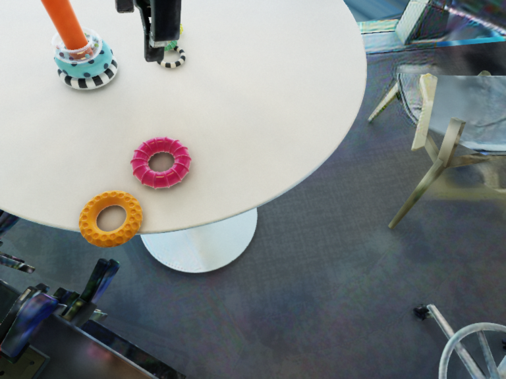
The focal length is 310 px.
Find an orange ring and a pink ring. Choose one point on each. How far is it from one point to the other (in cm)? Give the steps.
Orange ring: pixel (127, 228), depth: about 45.1 cm
Pink ring: pixel (141, 165), depth: about 49.2 cm
Difference in the image plane: about 9.4 cm
Depth difference = 49.2 - 45.1 = 4.1 cm
Straight-line distance = sqrt(difference in the image plane^2 + depth difference^2) = sqrt(9.4^2 + 4.1^2) = 10.3 cm
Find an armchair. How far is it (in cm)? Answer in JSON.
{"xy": [477, 116], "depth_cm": 156.9}
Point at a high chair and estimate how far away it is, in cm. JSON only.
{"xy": [470, 362], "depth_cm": 125.6}
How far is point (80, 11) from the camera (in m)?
0.682
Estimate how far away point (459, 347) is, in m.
1.292
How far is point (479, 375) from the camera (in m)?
1.230
